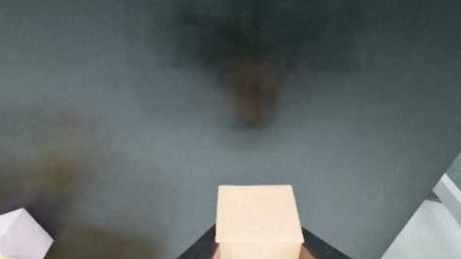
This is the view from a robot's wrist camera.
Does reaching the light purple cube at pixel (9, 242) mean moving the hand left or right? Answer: From the hand's current position, the light purple cube at pixel (9, 242) is to the left.
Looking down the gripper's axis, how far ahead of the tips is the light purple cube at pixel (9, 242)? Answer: Moving straight along its axis, the tool tip reaches the level of the light purple cube at pixel (9, 242) after 38mm.
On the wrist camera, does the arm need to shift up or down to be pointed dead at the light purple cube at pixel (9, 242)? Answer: To point right at the light purple cube at pixel (9, 242), the image-frame shift for the gripper is down.
